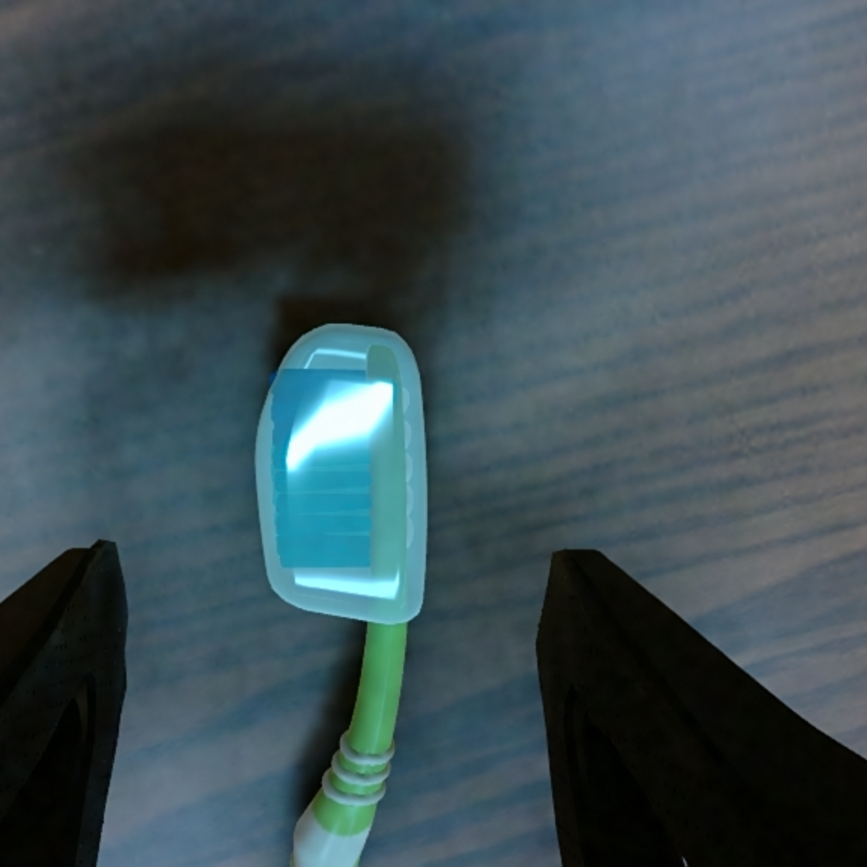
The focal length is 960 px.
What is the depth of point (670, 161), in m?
0.127
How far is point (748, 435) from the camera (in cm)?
13.6
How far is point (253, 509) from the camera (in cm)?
14.0
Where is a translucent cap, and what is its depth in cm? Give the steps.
Pixel: (346, 535)
Edges: (340, 323), (340, 616)
Apparent size = 616 − 323 = 293 px
Actual size ≈ 3.8 cm
Distance = focal length × actual size ÷ apparent size = 960 × 3.8 ÷ 293 = 12.5 cm
